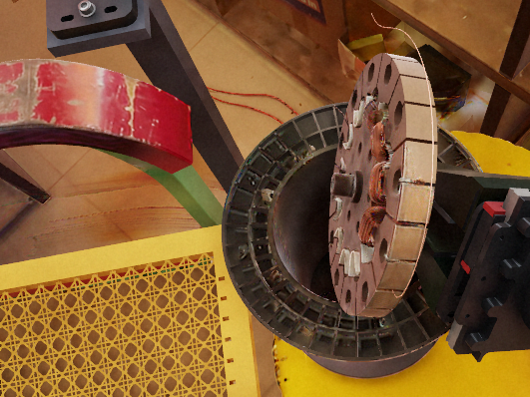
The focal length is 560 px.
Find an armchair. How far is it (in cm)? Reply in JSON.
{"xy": [51, 109], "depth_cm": 33.2}
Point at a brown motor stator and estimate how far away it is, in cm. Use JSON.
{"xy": [397, 173], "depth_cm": 22.7}
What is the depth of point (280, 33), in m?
1.081
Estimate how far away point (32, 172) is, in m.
1.121
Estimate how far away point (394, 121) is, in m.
0.234
